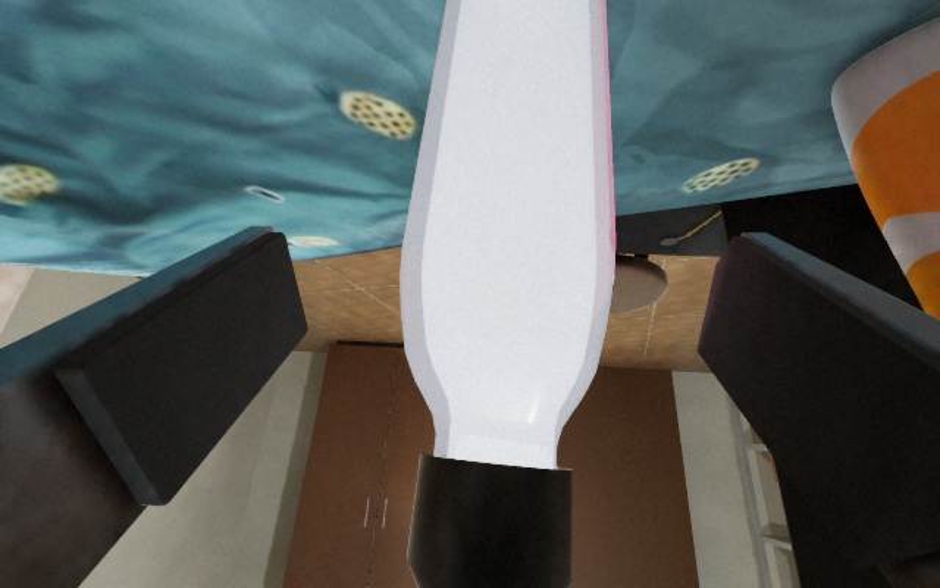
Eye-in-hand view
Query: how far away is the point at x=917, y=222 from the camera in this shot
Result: Approximately 13.7 centimetres.
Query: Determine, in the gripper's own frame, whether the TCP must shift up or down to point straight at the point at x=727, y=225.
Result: Down.
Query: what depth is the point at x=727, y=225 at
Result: Approximately 42.0 centimetres.
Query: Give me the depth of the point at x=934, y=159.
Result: Approximately 13.5 centimetres.
